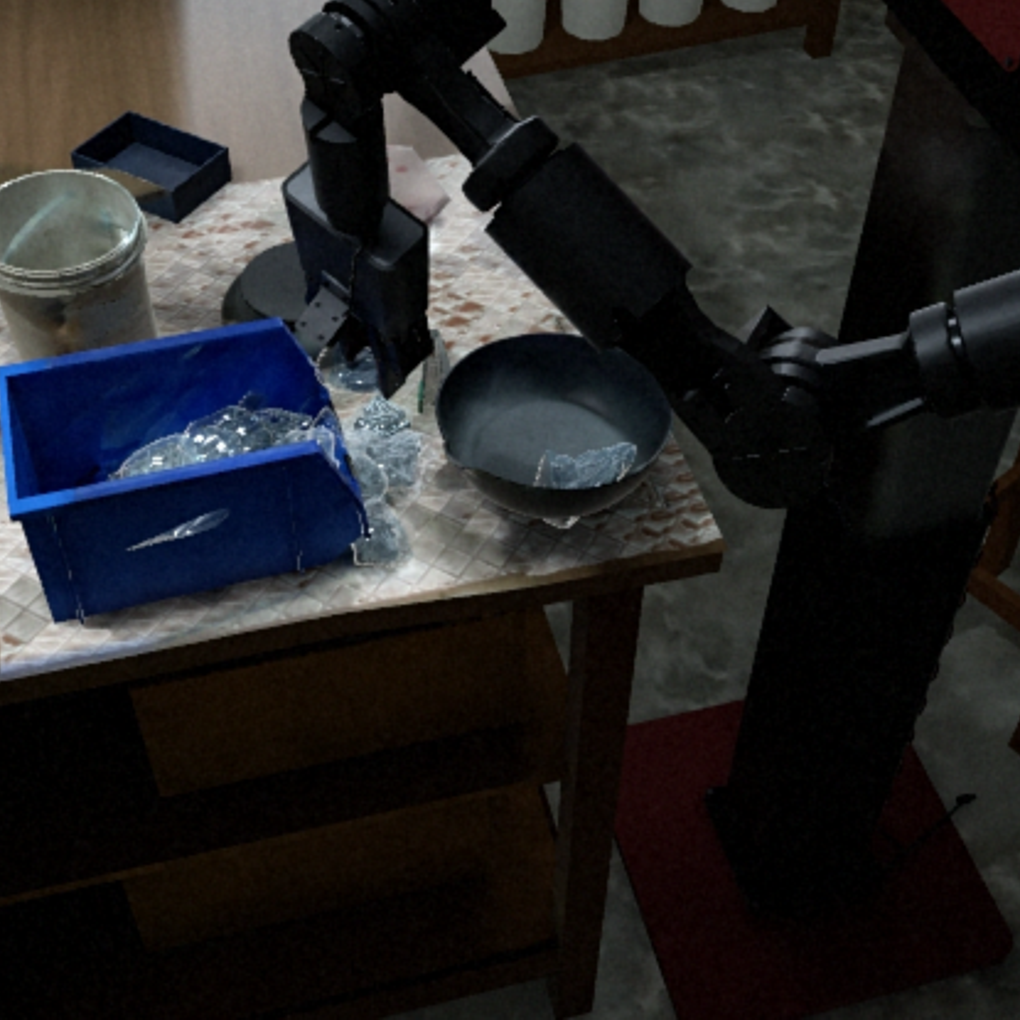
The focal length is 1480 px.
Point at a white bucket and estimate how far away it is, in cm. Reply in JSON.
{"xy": [57, 259], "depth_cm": 128.3}
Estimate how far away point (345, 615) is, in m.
1.141
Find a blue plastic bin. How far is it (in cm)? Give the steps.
Position in the image: (296, 502)
Opposite edges: (149, 339), (204, 589)
Size in the image = √((204 − 149)² + (589 − 339)²) = 256 px
Physical size ≈ 19.7 cm
Depth = focal length × physical size / size in the image = 1480 × 19.7 / 256 = 113.9 cm
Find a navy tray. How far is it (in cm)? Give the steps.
Position in the image: (133, 160)
Opposite edges: (86, 142), (218, 191)
Size in the image = √((218 − 86)² + (191 − 142)²) = 141 px
Physical size ≈ 14.4 cm
Depth = focal length × physical size / size in the image = 1480 × 14.4 / 141 = 151.1 cm
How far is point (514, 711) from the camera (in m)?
1.545
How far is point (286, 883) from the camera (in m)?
1.727
